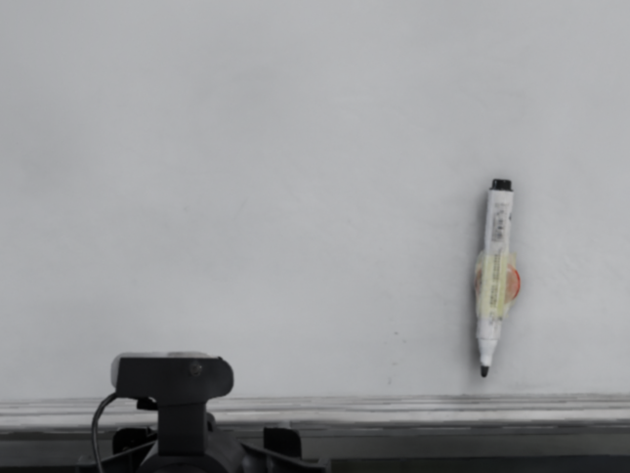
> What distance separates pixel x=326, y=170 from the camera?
3.36 m
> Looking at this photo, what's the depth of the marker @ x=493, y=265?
3.33 m
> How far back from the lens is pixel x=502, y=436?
3.44 m
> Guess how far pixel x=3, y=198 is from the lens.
3.36 m
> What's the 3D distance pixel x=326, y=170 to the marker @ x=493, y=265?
0.13 m
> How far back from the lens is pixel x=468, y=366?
3.36 m
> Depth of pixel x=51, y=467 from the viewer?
3.45 m
